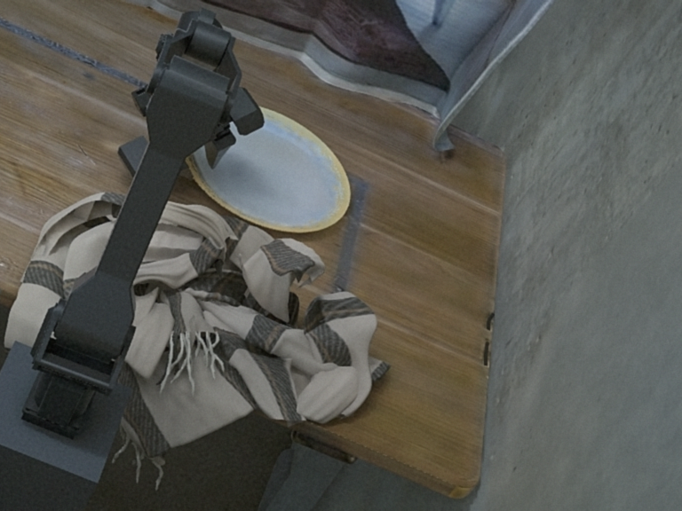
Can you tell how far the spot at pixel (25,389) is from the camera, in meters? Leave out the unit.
1.39

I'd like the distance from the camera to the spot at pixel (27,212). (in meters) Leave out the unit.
1.58

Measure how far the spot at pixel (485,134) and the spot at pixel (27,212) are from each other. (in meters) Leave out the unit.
1.01

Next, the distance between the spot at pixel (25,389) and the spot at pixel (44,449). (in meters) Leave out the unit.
0.08

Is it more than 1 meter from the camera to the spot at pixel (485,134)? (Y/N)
Y

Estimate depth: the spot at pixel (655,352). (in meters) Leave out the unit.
1.31

